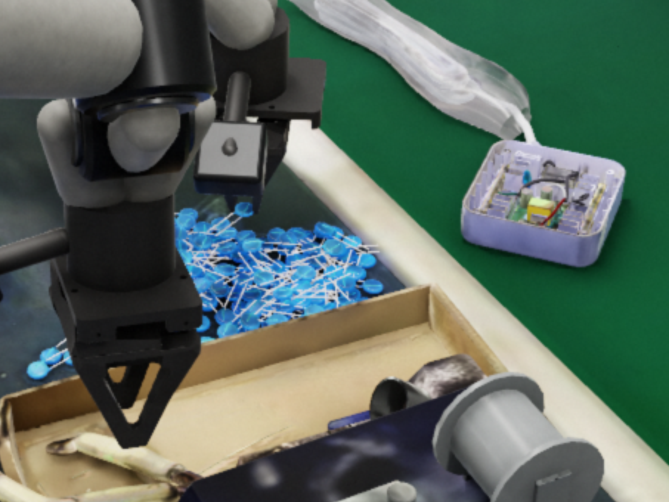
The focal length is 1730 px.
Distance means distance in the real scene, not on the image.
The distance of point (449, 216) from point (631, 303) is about one hundred fifty millimetres.
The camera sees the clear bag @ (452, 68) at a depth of one thousand three hundred forty-nine millimetres.
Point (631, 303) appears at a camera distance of one thousand one hundred seventy-nine millimetres.
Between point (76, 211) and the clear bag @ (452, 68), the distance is five hundred forty-seven millimetres.
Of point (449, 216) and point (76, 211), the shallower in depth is point (76, 211).
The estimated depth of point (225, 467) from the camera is one thousand thirty-two millimetres.
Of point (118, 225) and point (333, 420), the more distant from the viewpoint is point (333, 420).
